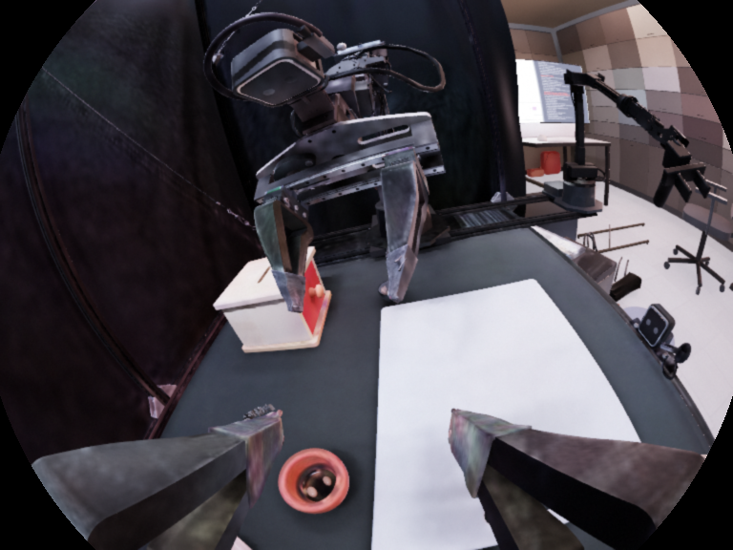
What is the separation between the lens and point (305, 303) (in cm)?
41.1

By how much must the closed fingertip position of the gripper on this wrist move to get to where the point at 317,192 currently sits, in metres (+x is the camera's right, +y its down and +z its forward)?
(-0.040, -0.119, 0.124)

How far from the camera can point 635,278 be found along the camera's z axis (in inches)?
42.14

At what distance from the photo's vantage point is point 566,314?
314 millimetres

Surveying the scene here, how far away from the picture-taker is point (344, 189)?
0.199m

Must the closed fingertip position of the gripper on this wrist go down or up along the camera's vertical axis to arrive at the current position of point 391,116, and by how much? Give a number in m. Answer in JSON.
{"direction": "up", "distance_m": 0.156}

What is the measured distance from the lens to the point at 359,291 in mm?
513

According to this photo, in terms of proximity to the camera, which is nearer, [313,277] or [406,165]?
[406,165]

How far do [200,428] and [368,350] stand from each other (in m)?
0.283

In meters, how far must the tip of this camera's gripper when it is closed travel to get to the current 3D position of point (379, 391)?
0.231

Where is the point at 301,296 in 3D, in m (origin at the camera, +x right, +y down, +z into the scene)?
(-0.046, 0.015, 0.184)

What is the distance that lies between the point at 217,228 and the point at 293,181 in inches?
20.18

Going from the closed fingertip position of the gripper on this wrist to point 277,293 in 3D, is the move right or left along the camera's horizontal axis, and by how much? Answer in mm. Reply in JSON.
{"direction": "left", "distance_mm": 124}

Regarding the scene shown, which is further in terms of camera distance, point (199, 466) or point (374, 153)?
point (374, 153)

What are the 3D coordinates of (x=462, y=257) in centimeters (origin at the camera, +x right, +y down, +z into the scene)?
(20.0, -3.7, 52.8)

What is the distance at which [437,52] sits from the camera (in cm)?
51.9

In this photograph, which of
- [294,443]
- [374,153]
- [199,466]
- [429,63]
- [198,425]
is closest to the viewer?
[199,466]

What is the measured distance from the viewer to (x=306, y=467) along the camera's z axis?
0.711 ft

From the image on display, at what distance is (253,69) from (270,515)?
370 millimetres

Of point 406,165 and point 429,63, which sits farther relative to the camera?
point 429,63

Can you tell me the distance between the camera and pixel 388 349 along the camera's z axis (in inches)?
13.95

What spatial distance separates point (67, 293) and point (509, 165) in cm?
104.8

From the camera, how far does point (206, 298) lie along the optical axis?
0.514 metres

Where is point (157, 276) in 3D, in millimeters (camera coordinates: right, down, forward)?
(-384, 3, 385)

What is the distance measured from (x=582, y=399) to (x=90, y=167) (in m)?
0.741

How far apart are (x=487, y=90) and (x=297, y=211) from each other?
682mm

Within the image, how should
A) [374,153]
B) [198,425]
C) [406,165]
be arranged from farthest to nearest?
1. [198,425]
2. [374,153]
3. [406,165]
